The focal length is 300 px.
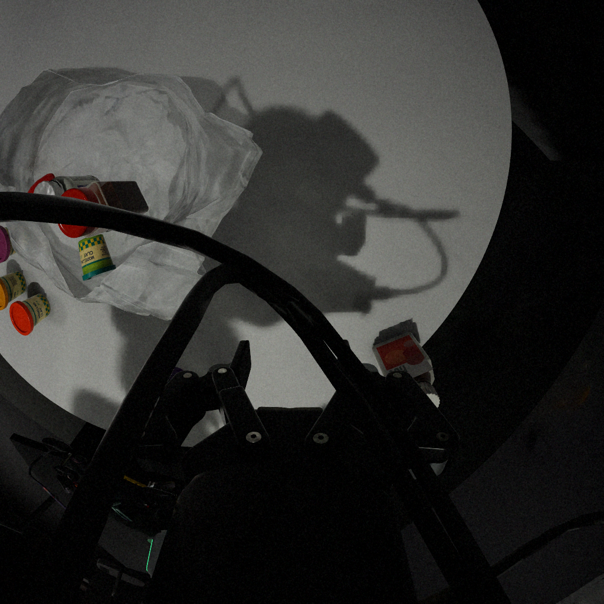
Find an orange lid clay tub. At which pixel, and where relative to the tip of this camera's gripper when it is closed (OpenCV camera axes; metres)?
[18, 280], offset (-0.421, -0.065, 0.101)

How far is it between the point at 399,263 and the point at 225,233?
0.198 meters

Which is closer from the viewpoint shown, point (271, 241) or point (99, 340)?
point (271, 241)

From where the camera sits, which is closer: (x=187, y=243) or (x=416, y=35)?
(x=187, y=243)

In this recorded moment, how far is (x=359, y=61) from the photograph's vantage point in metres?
0.244

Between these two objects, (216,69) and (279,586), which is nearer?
(279,586)

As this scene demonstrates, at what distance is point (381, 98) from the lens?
0.260 metres

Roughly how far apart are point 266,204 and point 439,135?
0.210m

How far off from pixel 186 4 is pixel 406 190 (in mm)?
349

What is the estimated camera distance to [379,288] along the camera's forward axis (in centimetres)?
33.8

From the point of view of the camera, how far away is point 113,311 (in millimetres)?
343

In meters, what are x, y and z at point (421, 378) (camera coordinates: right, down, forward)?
(0.122, 0.078, 0.281)

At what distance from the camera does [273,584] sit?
0.038 m

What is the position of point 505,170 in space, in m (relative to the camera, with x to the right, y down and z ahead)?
(0.251, -0.162, 0.285)

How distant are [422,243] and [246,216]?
0.199m

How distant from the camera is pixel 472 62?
9.27 inches

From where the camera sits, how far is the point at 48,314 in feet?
1.114

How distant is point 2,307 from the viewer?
278 mm

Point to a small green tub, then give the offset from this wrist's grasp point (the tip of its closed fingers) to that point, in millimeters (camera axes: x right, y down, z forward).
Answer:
(88, 249), offset (-236, -93, 70)
